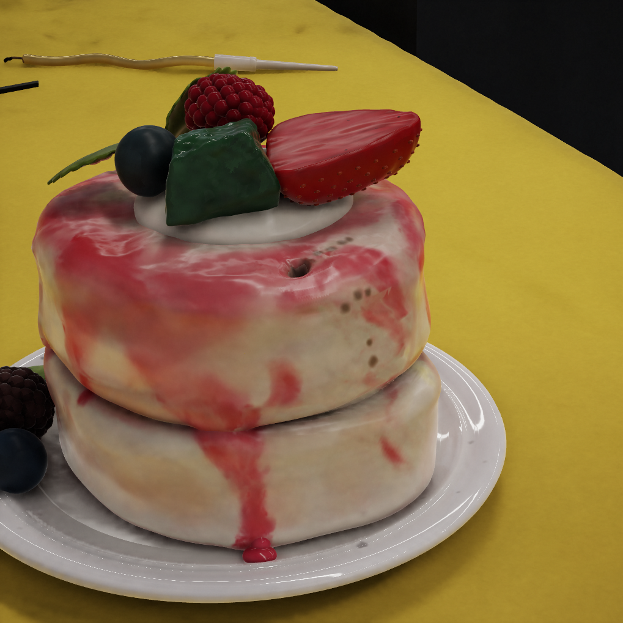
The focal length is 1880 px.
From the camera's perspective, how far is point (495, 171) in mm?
585

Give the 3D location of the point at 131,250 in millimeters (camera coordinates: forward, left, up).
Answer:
(378, 36, 12)

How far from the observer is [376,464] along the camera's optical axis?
1.265ft

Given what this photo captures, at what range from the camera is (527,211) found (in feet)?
1.832

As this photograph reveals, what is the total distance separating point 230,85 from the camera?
0.395 meters

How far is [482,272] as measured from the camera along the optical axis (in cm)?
52.2

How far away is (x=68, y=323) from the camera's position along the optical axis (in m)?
0.384

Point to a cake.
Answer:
(181, 350)

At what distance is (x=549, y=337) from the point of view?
0.487 meters

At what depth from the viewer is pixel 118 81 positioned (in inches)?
26.11

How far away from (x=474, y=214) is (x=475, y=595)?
191mm

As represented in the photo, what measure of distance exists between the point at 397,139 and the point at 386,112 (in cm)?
1.4

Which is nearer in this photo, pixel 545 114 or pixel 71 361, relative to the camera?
pixel 71 361

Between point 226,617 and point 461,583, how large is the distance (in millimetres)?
50

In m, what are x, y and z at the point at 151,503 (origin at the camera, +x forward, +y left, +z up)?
(0.385, 0.033, -0.039)

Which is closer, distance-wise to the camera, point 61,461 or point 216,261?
point 216,261

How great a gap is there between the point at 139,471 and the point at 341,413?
0.043 meters

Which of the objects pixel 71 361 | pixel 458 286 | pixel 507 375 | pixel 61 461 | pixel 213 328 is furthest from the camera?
pixel 458 286
